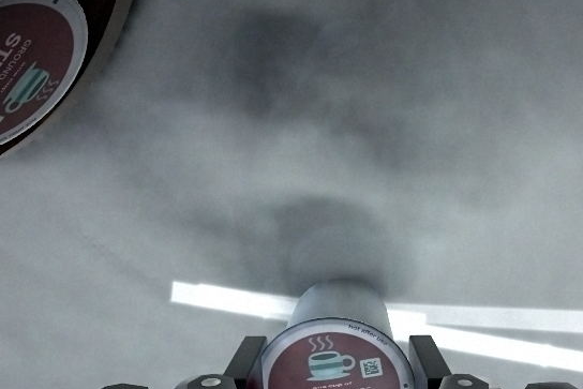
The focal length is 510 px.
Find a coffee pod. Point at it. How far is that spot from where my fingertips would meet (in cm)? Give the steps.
Where the fingertips would meet: pixel (339, 363), depth ≈ 17.2 cm
Coffee pod: pixel (313, 377), depth ≈ 15.7 cm
Ahead = object depth - fingertip depth = 15.7 - 17.2 = -1.5 cm
Right of the fingertips ≈ -0.8 cm
Down from the fingertips ≈ -0.1 cm
Straight-line distance = √(ahead² + right² + down²) = √((-1.5)² + (-0.8)² + (-0.1)²) = 1.7 cm
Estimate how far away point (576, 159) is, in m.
0.176
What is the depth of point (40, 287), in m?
0.195
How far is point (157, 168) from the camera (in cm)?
17.9
